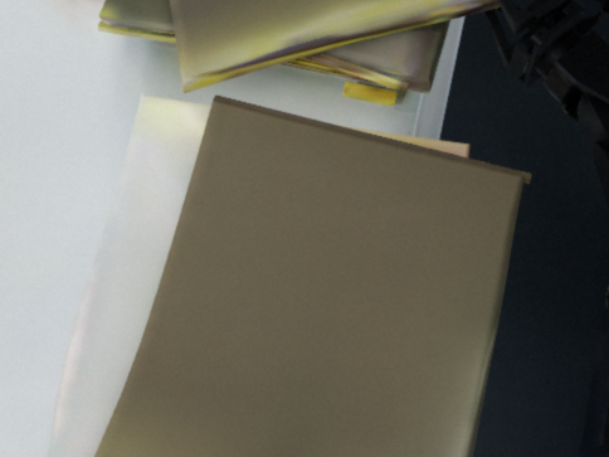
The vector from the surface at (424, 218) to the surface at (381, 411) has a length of 7.9 inches.
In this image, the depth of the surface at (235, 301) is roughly 44.2 inches.
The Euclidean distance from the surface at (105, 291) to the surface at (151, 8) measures 12.3 inches.
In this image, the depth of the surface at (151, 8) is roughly 47.6 inches.
